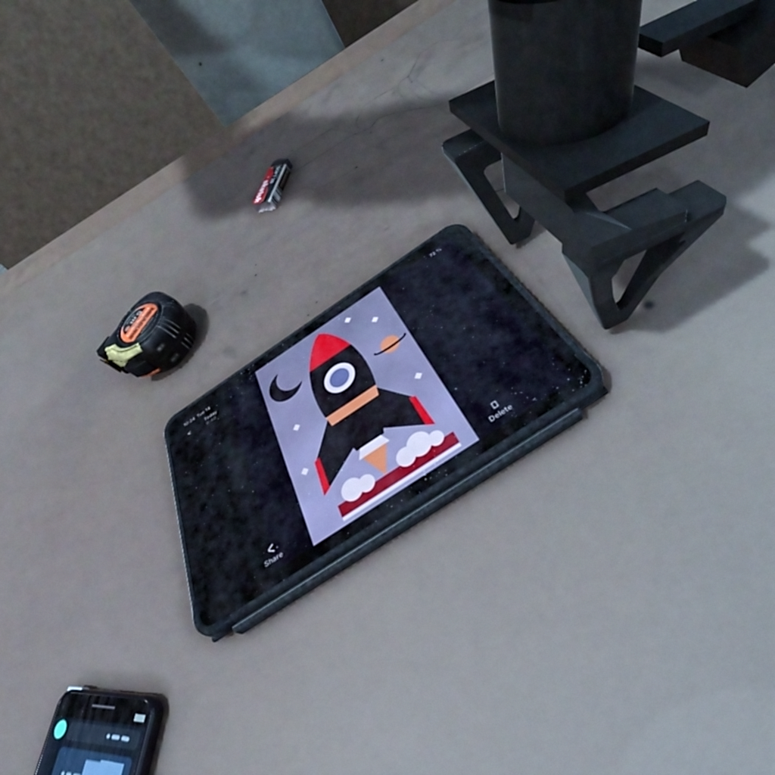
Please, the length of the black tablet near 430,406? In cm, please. 25.7
